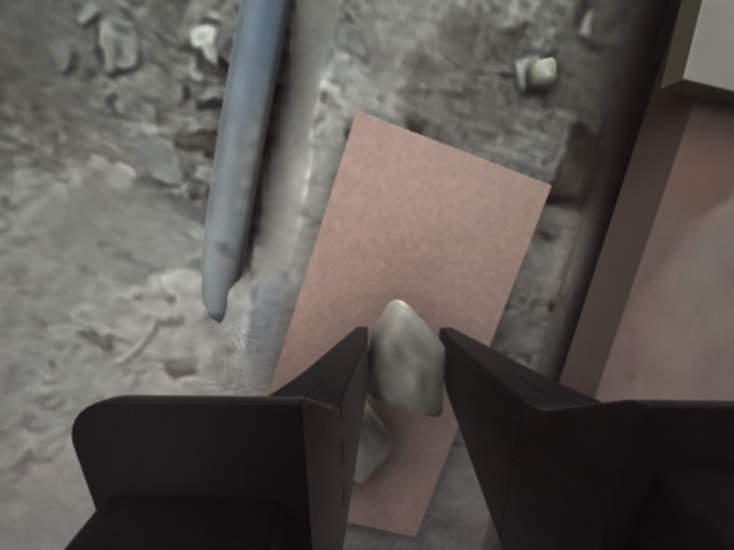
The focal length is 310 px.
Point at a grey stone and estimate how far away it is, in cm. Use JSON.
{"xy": [391, 361], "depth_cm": 9.7}
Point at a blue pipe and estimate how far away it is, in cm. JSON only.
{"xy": [216, 262], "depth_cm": 14.2}
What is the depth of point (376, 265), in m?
0.15
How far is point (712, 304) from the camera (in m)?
0.14
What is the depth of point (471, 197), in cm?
14.6
